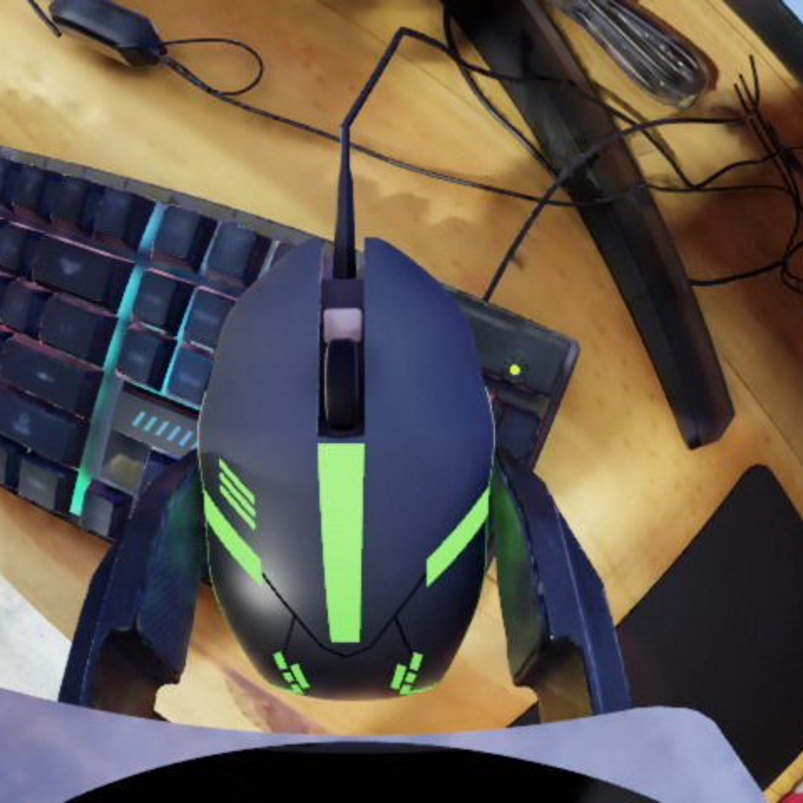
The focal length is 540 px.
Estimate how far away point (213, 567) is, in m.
0.109
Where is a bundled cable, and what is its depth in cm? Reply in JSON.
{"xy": [628, 27], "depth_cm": 16.3}
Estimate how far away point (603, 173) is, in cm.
17.6
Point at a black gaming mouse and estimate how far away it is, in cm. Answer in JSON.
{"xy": [367, 567], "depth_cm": 10.1}
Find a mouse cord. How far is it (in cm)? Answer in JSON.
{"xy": [348, 260], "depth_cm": 11.9}
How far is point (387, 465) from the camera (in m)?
0.102
